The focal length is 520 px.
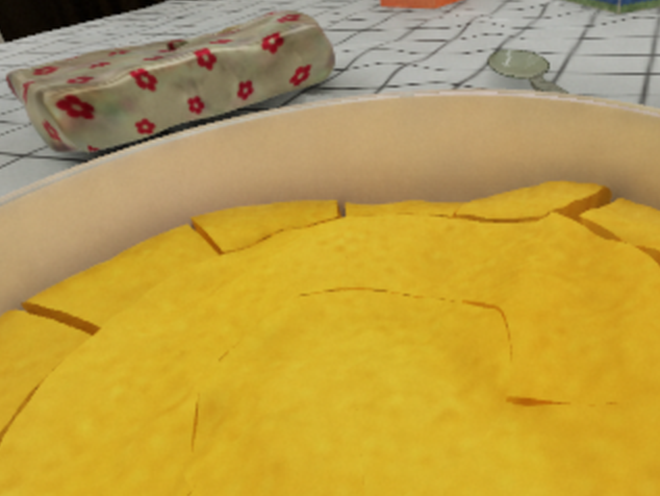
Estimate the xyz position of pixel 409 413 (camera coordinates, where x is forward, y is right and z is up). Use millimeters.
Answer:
(52, 8, -17)

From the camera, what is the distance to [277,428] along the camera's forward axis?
5.2 centimetres

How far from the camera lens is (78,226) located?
9.2 centimetres

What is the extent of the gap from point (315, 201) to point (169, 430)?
5.5 centimetres

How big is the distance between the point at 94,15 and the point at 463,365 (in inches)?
41.49

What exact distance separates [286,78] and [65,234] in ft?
0.773

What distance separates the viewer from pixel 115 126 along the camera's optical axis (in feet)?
0.891

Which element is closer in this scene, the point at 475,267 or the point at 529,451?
the point at 529,451

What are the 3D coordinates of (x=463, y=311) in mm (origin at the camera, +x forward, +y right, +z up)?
(64, 17, -8)

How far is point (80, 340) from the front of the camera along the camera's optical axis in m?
0.079

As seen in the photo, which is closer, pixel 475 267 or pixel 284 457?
pixel 284 457

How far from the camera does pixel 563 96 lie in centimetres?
8.1

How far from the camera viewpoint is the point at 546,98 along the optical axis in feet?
0.273

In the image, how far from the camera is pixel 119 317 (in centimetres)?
7.9

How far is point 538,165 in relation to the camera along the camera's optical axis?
0.292 ft

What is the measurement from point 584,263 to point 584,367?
19mm

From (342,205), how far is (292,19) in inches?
9.46

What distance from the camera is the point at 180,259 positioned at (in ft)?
0.300

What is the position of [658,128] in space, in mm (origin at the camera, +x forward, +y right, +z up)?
(69, 49, 18)
